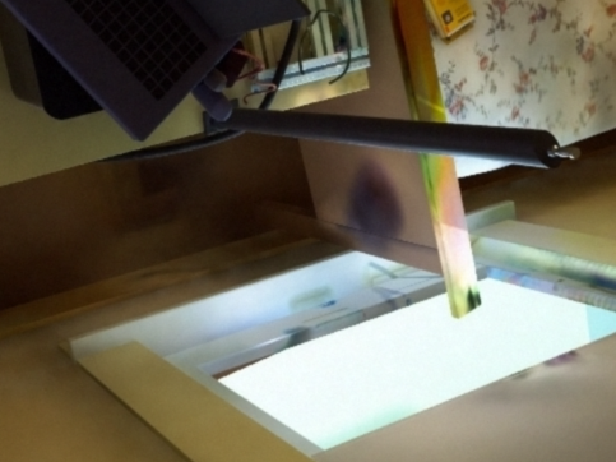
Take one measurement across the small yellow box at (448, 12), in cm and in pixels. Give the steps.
True size ≈ 8.5 cm
Opposite edges: (432, 20), (469, 4)
Size in the image = √((469 − 432)² + (20 − 4)²) = 40 px
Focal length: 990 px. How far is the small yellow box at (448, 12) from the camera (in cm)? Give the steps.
Distance from the camera = focal length × true size / size in the image = 990 × 8.5 / 40 = 210.4 cm
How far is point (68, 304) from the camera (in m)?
2.401
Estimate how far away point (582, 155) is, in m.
2.996
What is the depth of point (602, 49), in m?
2.191
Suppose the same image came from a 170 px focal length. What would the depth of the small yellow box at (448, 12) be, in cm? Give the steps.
Distance from the camera = focal length × true size / size in the image = 170 × 8.5 / 40 = 36.1 cm
